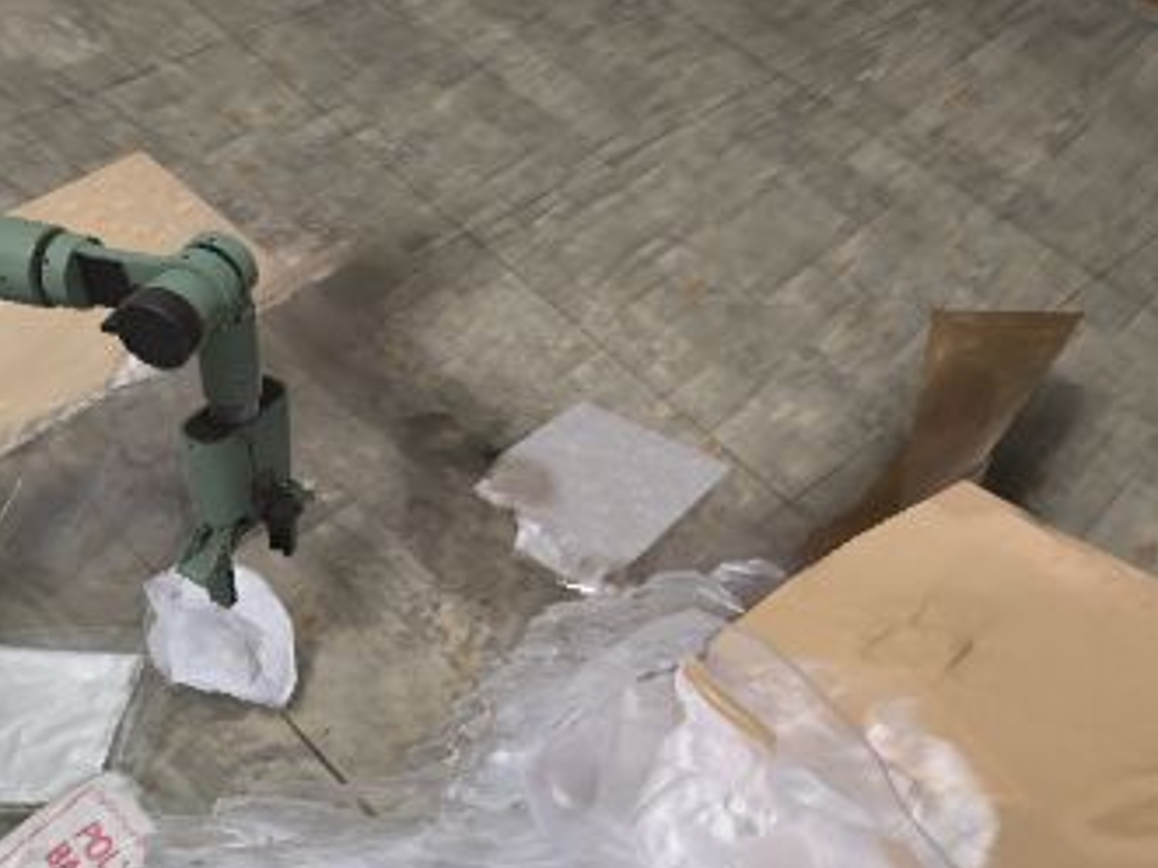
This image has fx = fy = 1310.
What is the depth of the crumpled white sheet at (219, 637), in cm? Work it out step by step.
Actual span ≈ 14.2 cm
Endpoints: (147, 641), (293, 633)
Span in pixels = √((293 - 147)² + (641 - 633)²) = 146 px
Distance from the camera = focal length · actual span / span in pixels = 1310 · 14.2 / 146 = 127.4 cm
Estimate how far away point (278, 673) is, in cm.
126.1
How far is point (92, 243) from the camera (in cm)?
96.0
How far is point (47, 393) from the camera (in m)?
1.52
